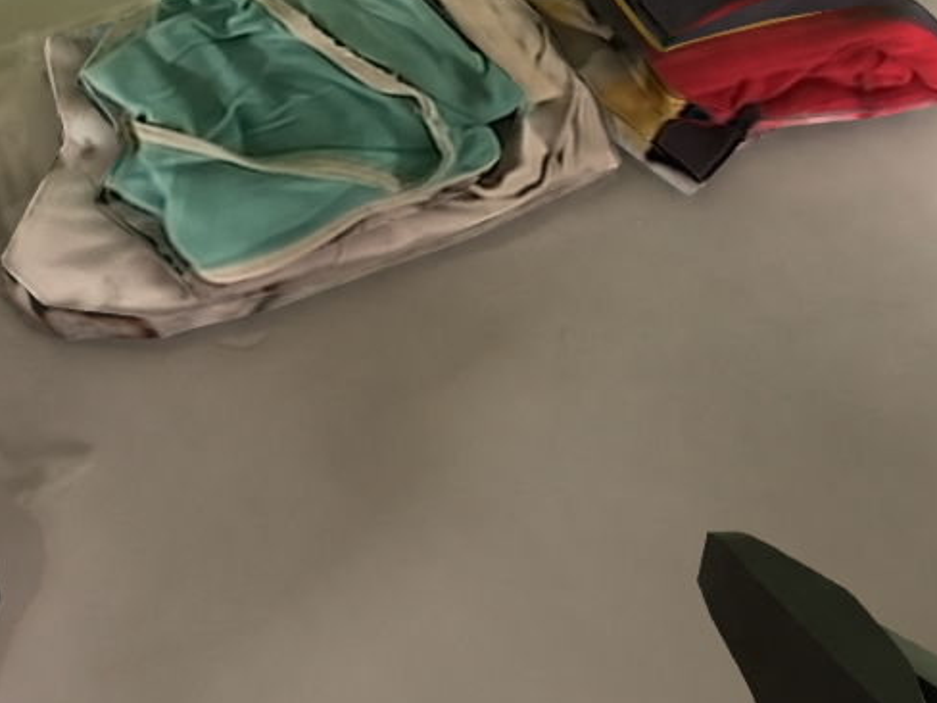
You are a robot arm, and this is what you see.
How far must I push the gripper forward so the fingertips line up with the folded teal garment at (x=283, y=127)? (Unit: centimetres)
About 25.1 centimetres.
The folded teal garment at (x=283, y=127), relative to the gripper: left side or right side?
Left.
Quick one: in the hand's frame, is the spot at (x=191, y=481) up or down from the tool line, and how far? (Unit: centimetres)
10.9 centimetres down.
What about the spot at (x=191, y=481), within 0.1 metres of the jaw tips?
Nope.
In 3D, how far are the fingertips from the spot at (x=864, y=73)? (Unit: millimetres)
About 379 millimetres.
